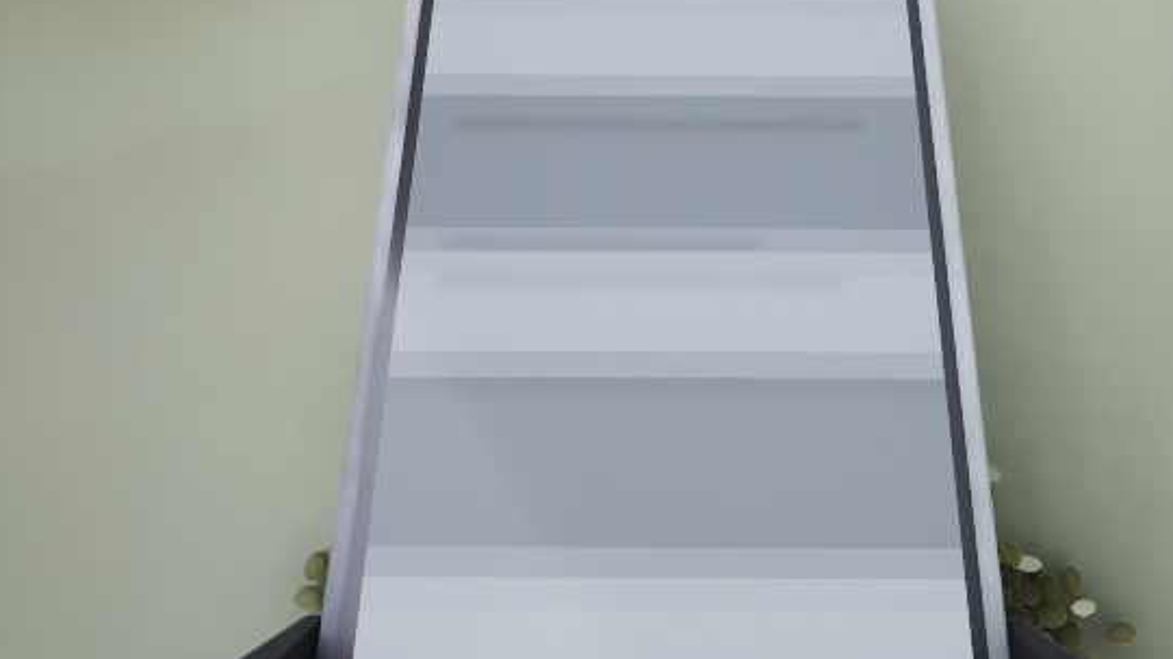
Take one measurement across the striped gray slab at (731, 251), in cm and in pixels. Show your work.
Real size ≈ 7.5 cm
Opposite edges: (370, 251), (962, 251)
Size in pixels = 962 − 370 = 592 px
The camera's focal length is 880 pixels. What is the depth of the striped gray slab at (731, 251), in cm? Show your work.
Depth = focal length × real size ÷ size in pixels = 880 × 7.5 ÷ 592 = 11.1 cm
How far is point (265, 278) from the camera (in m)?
0.185
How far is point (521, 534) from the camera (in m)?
0.100
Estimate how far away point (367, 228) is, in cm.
18.9
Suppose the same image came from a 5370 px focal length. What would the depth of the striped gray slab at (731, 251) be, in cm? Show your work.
Depth = focal length × real size ÷ size in pixels = 5370 × 7.5 ÷ 592 = 68.0 cm
